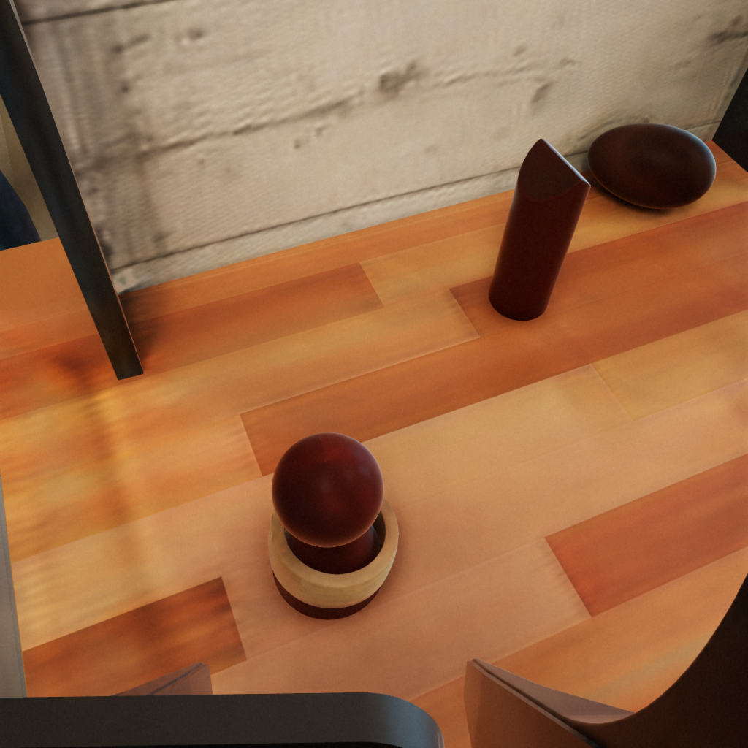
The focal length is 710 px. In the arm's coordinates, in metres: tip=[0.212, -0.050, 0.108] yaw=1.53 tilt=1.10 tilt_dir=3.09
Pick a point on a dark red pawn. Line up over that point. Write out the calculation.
Dark red pawn: at (313, 472)
Spot straight below the gripper: (338, 735)
Error right in the image ≈ -0.007 m
Error up in the image ≈ 0.050 m
Image right, in the arm's axes = (cos(yaw), sin(yaw)) = (cos(1.53), sin(1.53)) = (0.041, 0.999)
Image up, in the arm's axes = (-sin(yaw), cos(yaw)) = (-0.999, 0.041)
Move = error right × image right + error up × image up = -0.007 × (0.041, 0.999) + 0.050 × (-0.999, 0.041) = (-0.050, -0.005) m
Goal = tip + move = (0.212, -0.050) + (-0.050, -0.005) = (0.162, -0.055) m
Length of the move = √((-0.050)² + (-0.005)²) = 0.050 m
Lined up to begin with (within 0.02 m)? 0.050 ≥ 0.02, so no
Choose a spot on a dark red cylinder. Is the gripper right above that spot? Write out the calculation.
Dark red cylinder: at (539, 223)
Spot straight below the gripper: (338, 735)
Error right in the image ≈ 0.073 m
Error up in the image ≈ 0.163 m
Image right, in the arm's axes = (cos(yaw), sin(yaw)) = (cos(1.53), sin(1.53)) = (0.041, 0.999)
Image up, in the arm's axes = (-sin(yaw), cos(yaw)) = (-0.999, 0.041)
Move = error right × image right + error up × image up = 0.073 × (0.041, 0.999) + 0.163 × (-0.999, 0.041) = (-0.160, 0.080) m
Goal = tip + move = (0.212, -0.050) + (-0.160, 0.080) = (0.052, 0.030) m
Length of the move = √((-0.160)² + 0.080²) = 0.179 m
Lined up (within 0.02 m)? 0.179 ≥ 0.02, so no
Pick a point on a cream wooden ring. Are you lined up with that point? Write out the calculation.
Cream wooden ring: at (304, 588)
Spot straight below the gripper: (338, 735)
Error right in the image ≈ -0.010 m
Error up in the image ≈ 0.036 m
Image right, in the arm's axes = (cos(yaw), sin(yaw)) = (cos(1.53), sin(1.53)) = (0.041, 0.999)
Image up, in the arm's axes = (-sin(yaw), cos(yaw)) = (-0.999, 0.041)
Move = error right × image right + error up × image up = -0.010 × (0.041, 0.999) + 0.036 × (-0.999, 0.041) = (-0.036, -0.009) m
Goal = tip + move = (0.212, -0.050) + (-0.036, -0.009) = (0.176, -0.059) m
Length of the move = √((-0.036)² + (-0.009)²) = 0.037 m
Lined up (within 0.02 m)? 0.037 ≥ 0.02, so no
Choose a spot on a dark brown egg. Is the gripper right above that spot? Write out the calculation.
Dark brown egg: at (656, 161)
Spot straight below the gripper: (338, 735)
Error right in the image ≈ 0.146 m
Error up in the image ≈ 0.232 m
Image right, in the arm's axes = (cos(yaw), sin(yaw)) = (cos(1.53), sin(1.53)) = (0.041, 0.999)
Image up, in the arm's axes = (-sin(yaw), cos(yaw)) = (-0.999, 0.041)
Move = error right × image right + error up × image up = 0.146 × (0.041, 0.999) + 0.232 × (-0.999, 0.041) = (-0.226, 0.155) m
Goal = tip + move = (0.212, -0.050) + (-0.226, 0.155) = (-0.014, 0.105) m
Length of the move = √((-0.226)² + 0.155²) = 0.274 m
Lined up (within 0.02 m)? 0.274 ≥ 0.02, so no
